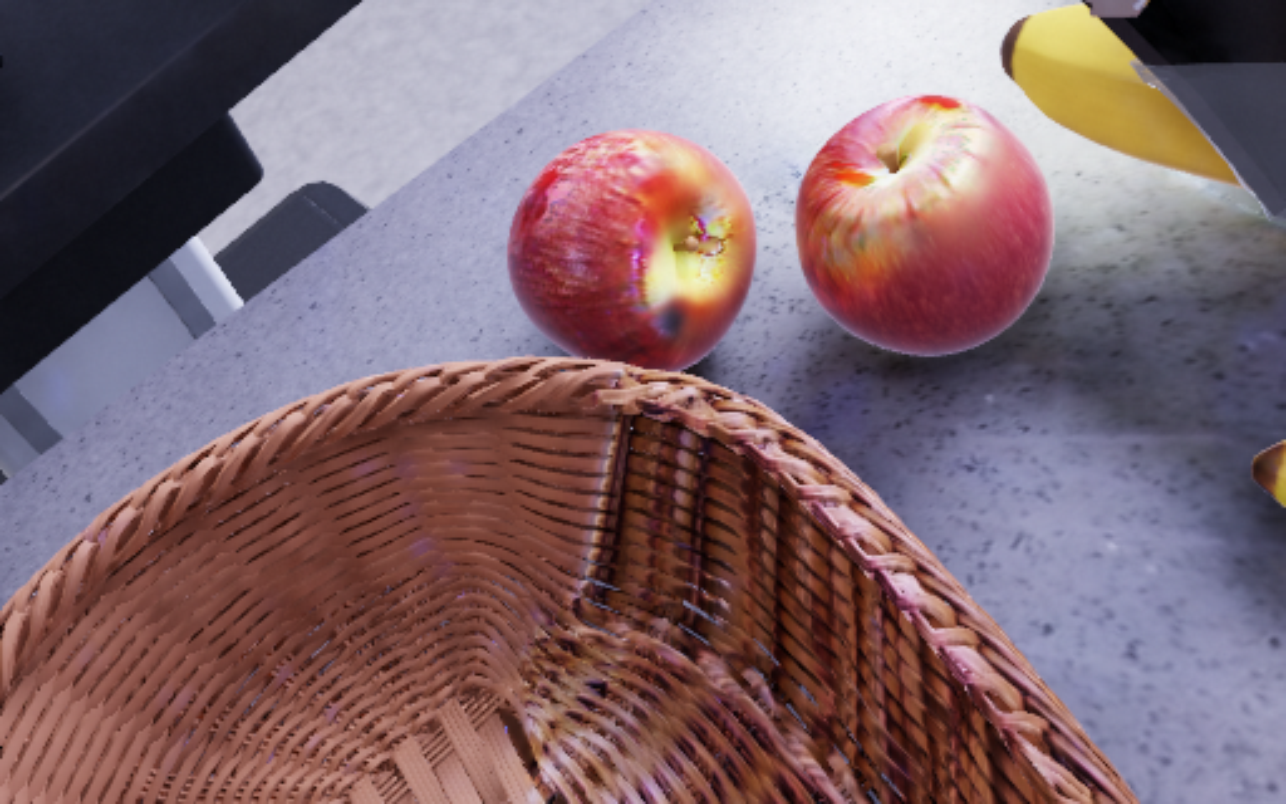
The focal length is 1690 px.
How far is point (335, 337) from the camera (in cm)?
58.7
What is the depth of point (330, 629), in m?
0.505
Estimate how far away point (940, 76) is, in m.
0.590
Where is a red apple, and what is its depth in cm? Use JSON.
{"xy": [644, 255], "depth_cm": 49.3}
